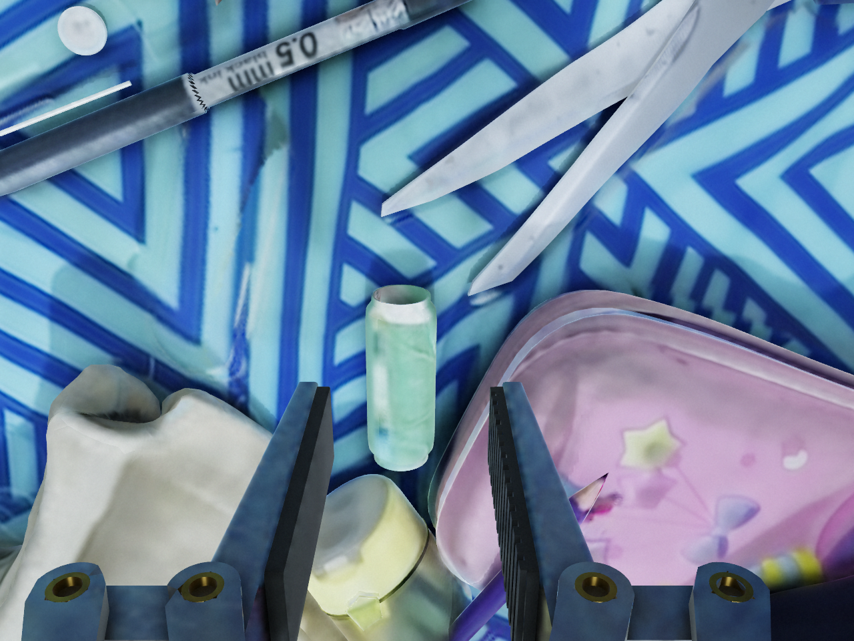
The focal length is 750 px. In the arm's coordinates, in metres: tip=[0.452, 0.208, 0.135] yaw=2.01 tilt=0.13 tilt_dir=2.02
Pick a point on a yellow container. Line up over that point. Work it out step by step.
Yellow container: at (354, 534)
Spot straight below the gripper: (394, 347)
Gap right in the image ≈ -0.015 m
Gap up in the image ≈ -0.055 m
Image right, in the arm's axes = (cos(yaw), sin(yaw)) = (cos(2.01), sin(2.01)) = (-0.425, 0.905)
Image up, in the arm's axes = (-sin(yaw), cos(yaw)) = (-0.905, -0.425)
Move = gap right × image right + gap up × image up = -0.015 × (-0.425, 0.905) + (-0.055) × (-0.905, -0.425) = (0.056, 0.010) m
Target = tip + move = (0.452, 0.208) + (0.056, 0.010) = (0.508, 0.218) m
Length of the move = √(0.056² + 0.010²) = 0.057 m
Lined up already (within 0.02 m)? 0.057 ≥ 0.02, so no
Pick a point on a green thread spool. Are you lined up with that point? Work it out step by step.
Green thread spool: at (412, 410)
Spot straight below the gripper: (394, 347)
Gap right in the image ≈ 0.005 m
Gap up in the image ≈ -0.021 m
Image right, in the arm's axes = (cos(yaw), sin(yaw)) = (cos(2.01), sin(2.01)) = (-0.425, 0.905)
Image up, in the arm's axes = (-sin(yaw), cos(yaw)) = (-0.905, -0.425)
Move = gap right × image right + gap up × image up = 0.005 × (-0.425, 0.905) + (-0.021) × (-0.905, -0.425) = (0.017, 0.013) m
Target = tip + move = (0.452, 0.208) + (0.017, 0.013) = (0.469, 0.221) m
Length of the move = √(0.017² + 0.013²) = 0.021 m
Lined up (within 0.02 m)? 0.021 ≥ 0.02, so no
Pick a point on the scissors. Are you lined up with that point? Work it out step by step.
Scissors: at (663, 49)
Spot straight below the gripper: (394, 347)
Gap right in the image ≈ 0.079 m
Gap up in the image ≈ 0.080 m
Image right, in the arm's axes = (cos(yaw), sin(yaw)) = (cos(2.01), sin(2.01)) = (-0.425, 0.905)
Image up, in the arm's axes = (-sin(yaw), cos(yaw)) = (-0.905, -0.425)
Move = gap right × image right + gap up × image up = 0.079 × (-0.425, 0.905) + 0.080 × (-0.905, -0.425) = (-0.106, 0.037) m
Target = tip + move = (0.452, 0.208) + (-0.106, 0.037) = (0.346, 0.245) m
Length of the move = √((-0.106)² + 0.037²) = 0.112 m
Lined up (within 0.02 m)? 0.112 ≥ 0.02, so no
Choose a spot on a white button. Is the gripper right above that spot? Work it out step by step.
White button: at (80, 40)
Spot straight below the gripper: (394, 347)
Gap right in the image ≈ -0.079 m
Gap up in the image ≈ 0.084 m
Image right, in the arm's axes = (cos(yaw), sin(yaw)) = (cos(2.01), sin(2.01)) = (-0.425, 0.905)
Image up, in the arm's axes = (-sin(yaw), cos(yaw)) = (-0.905, -0.425)
Move = gap right × image right + gap up × image up = -0.079 × (-0.425, 0.905) + 0.084 × (-0.905, -0.425) = (-0.042, -0.107) m
Target = tip + move = (0.452, 0.208) + (-0.042, -0.107) = (0.410, 0.101) m
Length of the move = √((-0.042)² + (-0.107)²) = 0.115 m
Lined up (within 0.02 m)? 0.115 ≥ 0.02, so no
